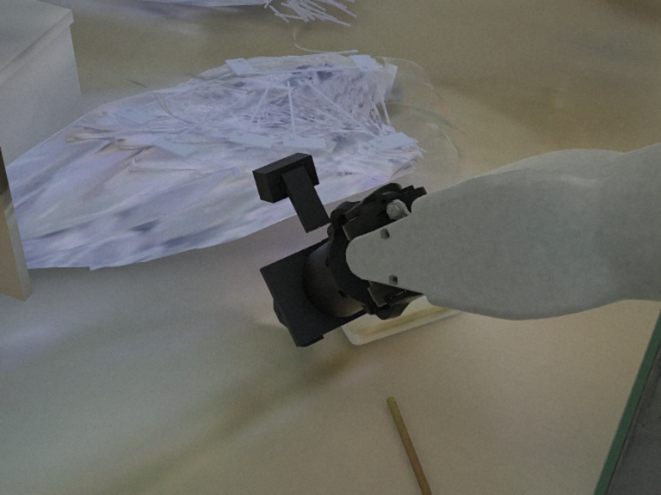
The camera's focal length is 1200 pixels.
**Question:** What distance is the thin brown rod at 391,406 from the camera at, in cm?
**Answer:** 96.0 centimeters

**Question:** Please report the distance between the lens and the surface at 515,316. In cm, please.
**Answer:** 71.9 centimeters

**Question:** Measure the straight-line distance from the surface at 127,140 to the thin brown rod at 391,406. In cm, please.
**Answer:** 32.6 centimeters

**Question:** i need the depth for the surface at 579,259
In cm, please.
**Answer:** 68.7 centimeters

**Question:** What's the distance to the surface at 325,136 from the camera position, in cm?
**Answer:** 107.7 centimeters

